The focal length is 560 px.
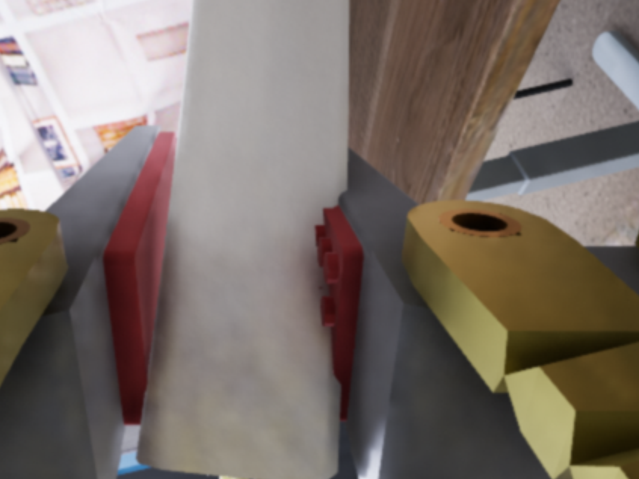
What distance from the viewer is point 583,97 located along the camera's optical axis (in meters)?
1.568

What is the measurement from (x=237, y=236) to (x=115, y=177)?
0.020 meters

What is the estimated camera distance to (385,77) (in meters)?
0.446

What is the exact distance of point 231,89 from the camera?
70 mm

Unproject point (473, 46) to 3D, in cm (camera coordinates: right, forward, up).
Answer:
(7.9, 32.5, 10.2)

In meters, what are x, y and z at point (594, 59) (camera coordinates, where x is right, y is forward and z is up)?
(0.623, 1.467, 0.413)

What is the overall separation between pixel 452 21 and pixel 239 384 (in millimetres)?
324

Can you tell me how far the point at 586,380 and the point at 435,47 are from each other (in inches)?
14.25

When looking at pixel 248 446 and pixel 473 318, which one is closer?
pixel 473 318

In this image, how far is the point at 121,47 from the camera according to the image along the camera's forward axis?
1.006m

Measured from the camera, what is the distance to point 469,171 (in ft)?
1.290

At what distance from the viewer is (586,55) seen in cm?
153.0

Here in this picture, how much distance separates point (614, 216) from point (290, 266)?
65.30 inches

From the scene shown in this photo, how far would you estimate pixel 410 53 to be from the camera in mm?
399

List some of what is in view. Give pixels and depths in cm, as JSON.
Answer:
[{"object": "long off-white slab", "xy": [206, 383], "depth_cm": 5.7}]

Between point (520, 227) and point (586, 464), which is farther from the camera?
point (520, 227)

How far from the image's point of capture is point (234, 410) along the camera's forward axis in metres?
0.056
